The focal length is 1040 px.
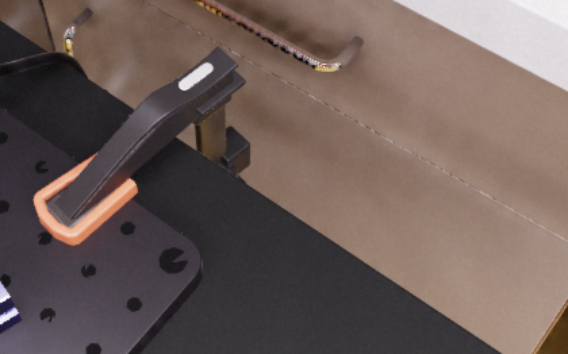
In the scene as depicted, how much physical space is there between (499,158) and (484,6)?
0.151 m

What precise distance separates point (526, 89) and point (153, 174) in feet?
0.631

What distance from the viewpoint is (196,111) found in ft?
1.486

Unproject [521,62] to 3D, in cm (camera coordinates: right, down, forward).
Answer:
(10.4, -5.0, 46.0)

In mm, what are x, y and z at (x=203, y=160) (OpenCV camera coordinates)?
(-37, -8, 479)

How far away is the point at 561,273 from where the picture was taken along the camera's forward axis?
63.2 centimetres

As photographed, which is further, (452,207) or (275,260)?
(452,207)

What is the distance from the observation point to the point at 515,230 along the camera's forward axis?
0.626m

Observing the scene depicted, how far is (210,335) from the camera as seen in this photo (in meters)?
0.436

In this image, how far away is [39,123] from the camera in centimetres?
48.7

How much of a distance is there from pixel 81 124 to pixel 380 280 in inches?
6.23

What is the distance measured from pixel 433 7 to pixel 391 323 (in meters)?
0.142

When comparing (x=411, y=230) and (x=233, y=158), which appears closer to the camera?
(x=233, y=158)

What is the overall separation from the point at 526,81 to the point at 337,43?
0.387 ft

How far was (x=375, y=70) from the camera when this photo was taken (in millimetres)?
587

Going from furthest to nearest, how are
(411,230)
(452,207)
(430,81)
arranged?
(411,230) > (452,207) > (430,81)

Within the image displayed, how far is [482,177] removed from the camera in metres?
0.604

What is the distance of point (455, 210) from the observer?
650mm

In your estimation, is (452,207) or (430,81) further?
(452,207)

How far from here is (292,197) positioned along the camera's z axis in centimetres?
77.1

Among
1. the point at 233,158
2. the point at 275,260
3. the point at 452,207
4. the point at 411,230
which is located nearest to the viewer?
the point at 275,260

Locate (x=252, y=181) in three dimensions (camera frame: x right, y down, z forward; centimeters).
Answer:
(-2.4, 0.4, 79.2)

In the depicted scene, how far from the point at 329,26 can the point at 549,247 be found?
0.612 ft
